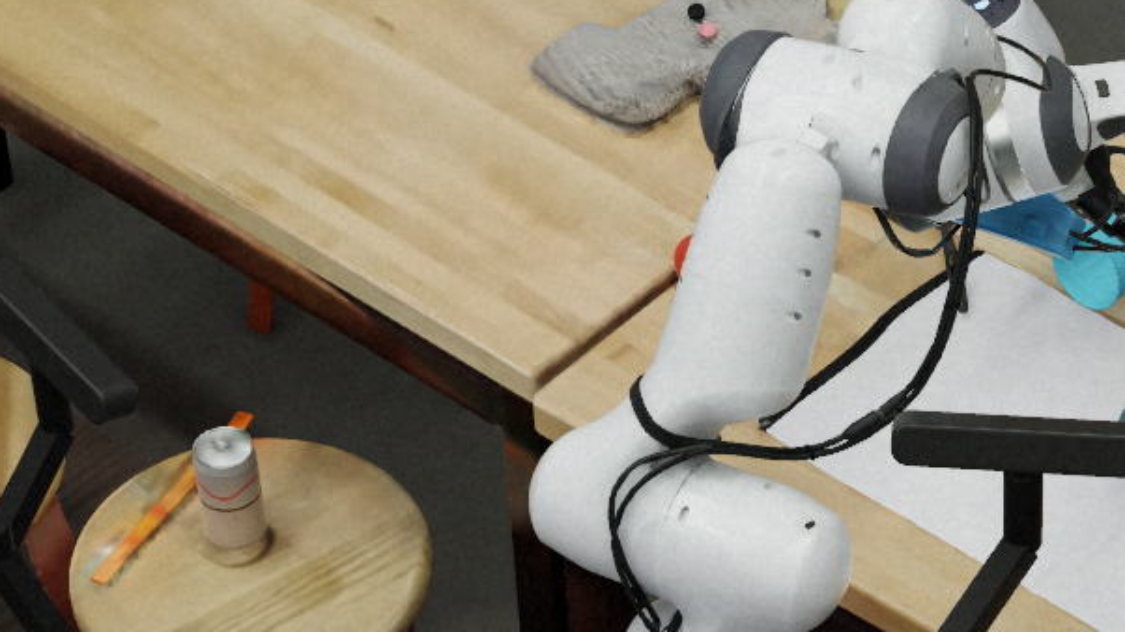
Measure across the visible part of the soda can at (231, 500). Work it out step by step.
Physical size ≈ 11.6 cm
Endpoints: (219, 428), (239, 549)
Size in pixels = √((239 - 219)² + (549 - 428)²) = 123 px
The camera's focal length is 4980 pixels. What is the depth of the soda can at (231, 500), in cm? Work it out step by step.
Depth = focal length · physical size / size in pixels = 4980 · 11.6 / 123 = 469.7 cm
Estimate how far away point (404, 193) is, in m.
4.477
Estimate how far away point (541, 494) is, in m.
3.708
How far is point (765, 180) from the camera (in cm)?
362.6
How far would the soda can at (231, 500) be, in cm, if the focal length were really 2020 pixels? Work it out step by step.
Depth = focal length · physical size / size in pixels = 2020 · 11.6 / 123 = 190.5 cm
